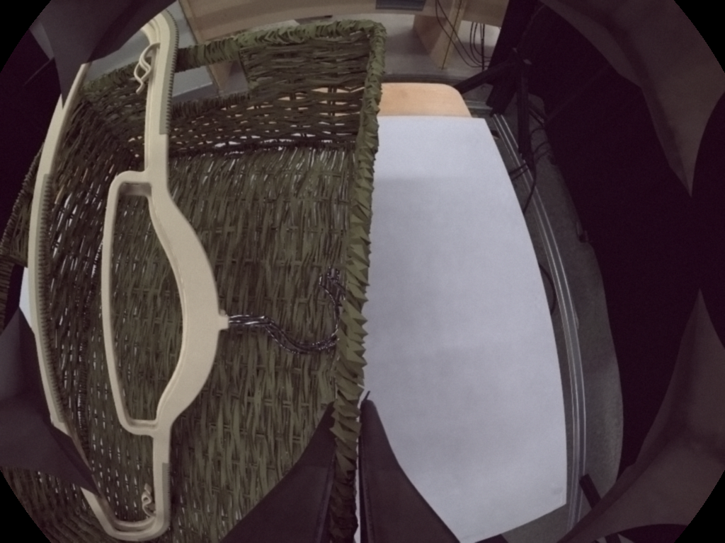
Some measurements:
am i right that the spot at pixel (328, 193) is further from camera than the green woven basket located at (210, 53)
yes
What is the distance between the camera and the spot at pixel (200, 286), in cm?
approximately 13.5 cm
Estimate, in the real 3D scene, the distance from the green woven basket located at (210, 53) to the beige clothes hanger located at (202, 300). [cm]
approximately 15.6 cm
